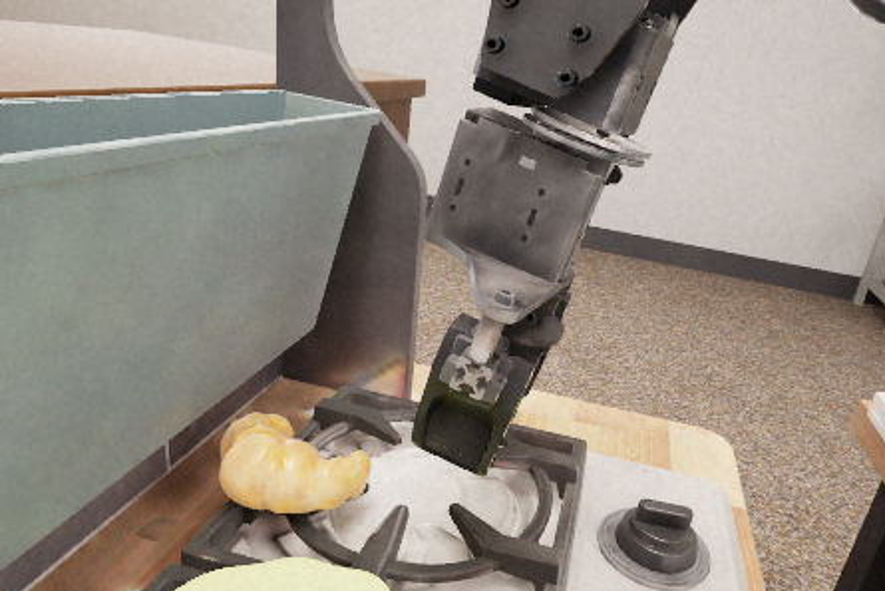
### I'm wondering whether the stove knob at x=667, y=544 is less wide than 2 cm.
No.

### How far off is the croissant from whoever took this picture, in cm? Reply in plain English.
In camera coordinates, the croissant has a depth of 24.0 cm.

